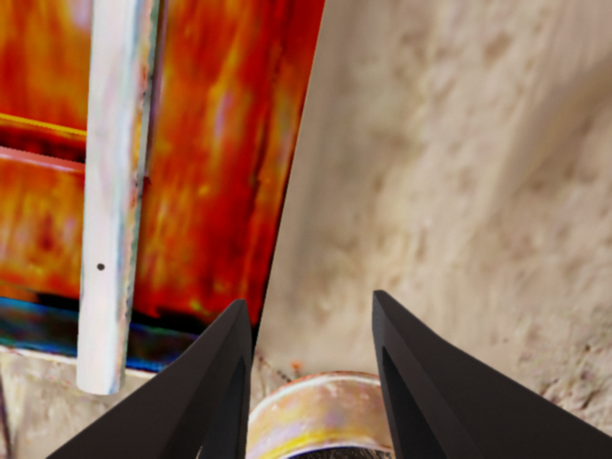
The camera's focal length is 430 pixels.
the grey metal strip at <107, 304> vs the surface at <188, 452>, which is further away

grey metal strip at <107, 304>

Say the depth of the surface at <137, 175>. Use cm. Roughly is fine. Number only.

15

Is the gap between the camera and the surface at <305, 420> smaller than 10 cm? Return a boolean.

False

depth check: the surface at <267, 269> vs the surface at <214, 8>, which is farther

surface at <267, 269>

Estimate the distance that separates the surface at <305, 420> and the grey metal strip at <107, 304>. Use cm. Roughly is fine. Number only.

10

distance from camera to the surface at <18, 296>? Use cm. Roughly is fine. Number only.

17

